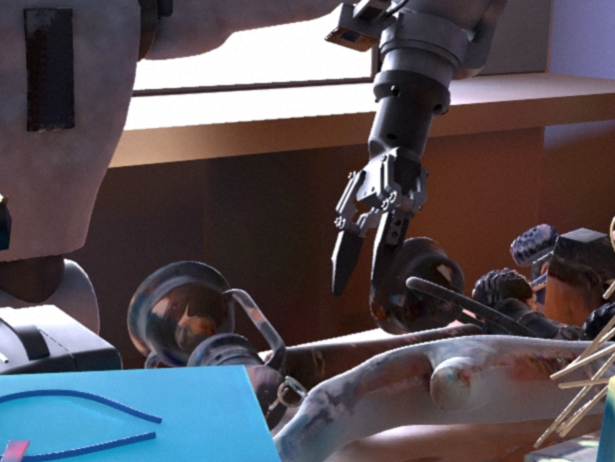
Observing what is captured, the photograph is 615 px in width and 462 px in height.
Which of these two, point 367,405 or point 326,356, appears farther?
point 326,356

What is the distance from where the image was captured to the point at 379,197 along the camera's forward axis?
39.05 inches

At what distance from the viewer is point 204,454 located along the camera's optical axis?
0.82 meters

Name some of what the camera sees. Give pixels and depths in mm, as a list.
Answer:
- blue cord (12, 451): 803 mm

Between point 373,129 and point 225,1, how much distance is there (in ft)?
1.63

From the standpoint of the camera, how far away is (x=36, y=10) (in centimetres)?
132.7

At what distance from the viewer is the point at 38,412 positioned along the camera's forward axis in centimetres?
89.1

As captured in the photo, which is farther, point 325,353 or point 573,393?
point 325,353

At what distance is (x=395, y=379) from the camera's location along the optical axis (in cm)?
124.3

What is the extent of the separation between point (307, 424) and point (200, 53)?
583mm

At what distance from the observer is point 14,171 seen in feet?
4.50

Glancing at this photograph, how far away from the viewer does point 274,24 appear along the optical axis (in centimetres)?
149.6

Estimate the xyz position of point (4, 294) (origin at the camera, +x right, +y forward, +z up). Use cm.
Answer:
(-37.4, 144.2, -7.8)

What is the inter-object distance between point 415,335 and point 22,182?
51.5cm

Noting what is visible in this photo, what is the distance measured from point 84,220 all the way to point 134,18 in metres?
0.26

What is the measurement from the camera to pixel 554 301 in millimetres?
1579

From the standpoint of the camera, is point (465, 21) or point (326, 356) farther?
point (326, 356)

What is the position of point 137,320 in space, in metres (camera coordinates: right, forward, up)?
(-0.209, 1.449, -0.110)
